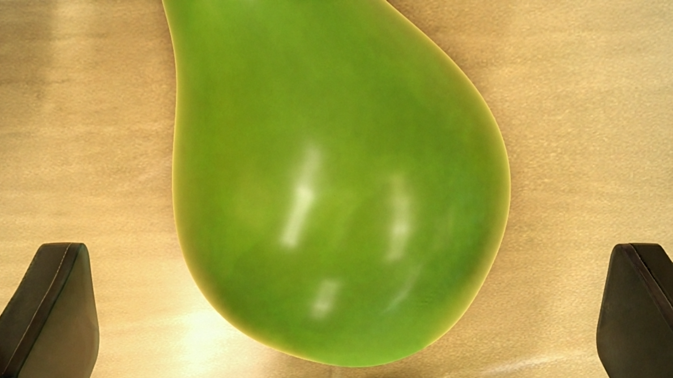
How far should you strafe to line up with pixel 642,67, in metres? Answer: right 0.067 m
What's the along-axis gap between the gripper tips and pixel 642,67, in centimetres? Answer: 4.9 cm
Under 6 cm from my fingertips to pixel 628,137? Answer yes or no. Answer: no
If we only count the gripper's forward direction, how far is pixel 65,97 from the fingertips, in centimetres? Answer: 4.8 cm
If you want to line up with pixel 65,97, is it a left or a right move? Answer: left
